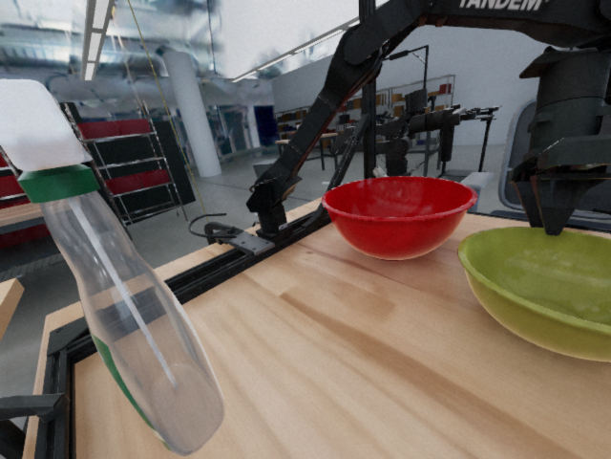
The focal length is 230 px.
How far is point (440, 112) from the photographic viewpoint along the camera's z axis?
0.729 meters

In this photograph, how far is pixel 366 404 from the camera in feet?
0.708

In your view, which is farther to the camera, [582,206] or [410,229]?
[582,206]

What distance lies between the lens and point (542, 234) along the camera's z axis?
0.992 feet

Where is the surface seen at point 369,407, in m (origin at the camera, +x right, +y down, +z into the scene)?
(0.060, 0.165, 0.213)

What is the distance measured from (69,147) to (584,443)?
388 mm

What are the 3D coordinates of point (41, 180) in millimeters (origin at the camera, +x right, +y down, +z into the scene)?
(-144, -27, 126)

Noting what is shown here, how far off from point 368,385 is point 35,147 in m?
0.296

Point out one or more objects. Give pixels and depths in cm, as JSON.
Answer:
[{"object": "red bowl", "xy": [389, 206], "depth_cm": 53.5}, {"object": "clear spray bottle", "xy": [169, 389], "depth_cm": 16.2}]

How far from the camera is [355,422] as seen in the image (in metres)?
0.205

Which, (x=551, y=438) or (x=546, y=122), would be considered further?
(x=546, y=122)

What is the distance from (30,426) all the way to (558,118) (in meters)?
0.669

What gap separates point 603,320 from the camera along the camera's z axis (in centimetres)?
24.9

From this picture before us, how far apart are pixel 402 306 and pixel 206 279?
0.321 metres

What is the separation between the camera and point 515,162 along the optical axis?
1.163 metres

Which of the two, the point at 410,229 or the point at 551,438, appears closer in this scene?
the point at 551,438

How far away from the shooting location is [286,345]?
0.286 m

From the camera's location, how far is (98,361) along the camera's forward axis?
0.984ft
